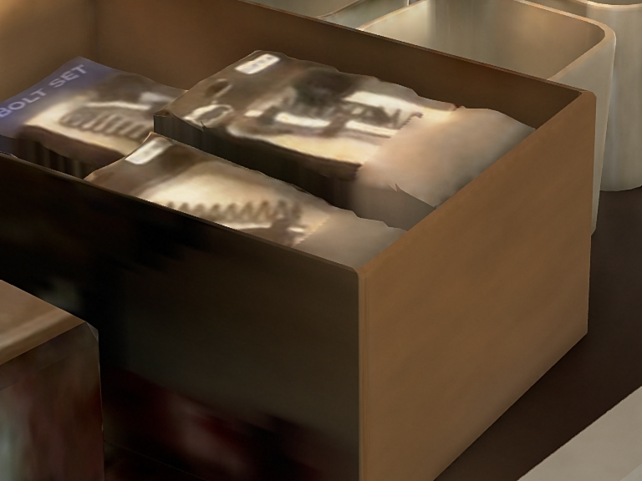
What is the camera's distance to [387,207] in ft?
2.270

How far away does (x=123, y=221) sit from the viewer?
663 mm

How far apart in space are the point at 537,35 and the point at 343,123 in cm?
11.4

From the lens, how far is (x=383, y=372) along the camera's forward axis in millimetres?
636

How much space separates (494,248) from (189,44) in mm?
175

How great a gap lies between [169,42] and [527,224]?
0.571 ft

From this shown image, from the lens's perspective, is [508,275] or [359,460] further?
[508,275]

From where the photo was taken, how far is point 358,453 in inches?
25.14

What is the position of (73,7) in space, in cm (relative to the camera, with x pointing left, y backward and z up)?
(8.1, -83.2, 7.7)

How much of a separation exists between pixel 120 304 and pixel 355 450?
0.081 meters

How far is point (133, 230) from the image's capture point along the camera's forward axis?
66.2 centimetres

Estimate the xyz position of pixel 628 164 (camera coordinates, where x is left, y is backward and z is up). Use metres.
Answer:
(-0.103, -0.843, 0.026)

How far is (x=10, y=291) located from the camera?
642 mm

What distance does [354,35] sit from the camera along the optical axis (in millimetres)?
770

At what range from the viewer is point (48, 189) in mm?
677

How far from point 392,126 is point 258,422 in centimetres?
11.4

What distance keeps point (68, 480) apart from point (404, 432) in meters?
0.088

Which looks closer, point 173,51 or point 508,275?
point 508,275

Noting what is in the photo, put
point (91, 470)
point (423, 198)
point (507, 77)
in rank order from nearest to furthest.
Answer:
point (91, 470)
point (423, 198)
point (507, 77)

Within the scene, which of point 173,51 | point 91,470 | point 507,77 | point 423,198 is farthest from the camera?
point 173,51

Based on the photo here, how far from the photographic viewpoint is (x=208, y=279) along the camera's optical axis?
651 mm

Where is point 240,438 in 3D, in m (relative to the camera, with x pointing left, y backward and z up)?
(0.021, -0.664, -0.052)
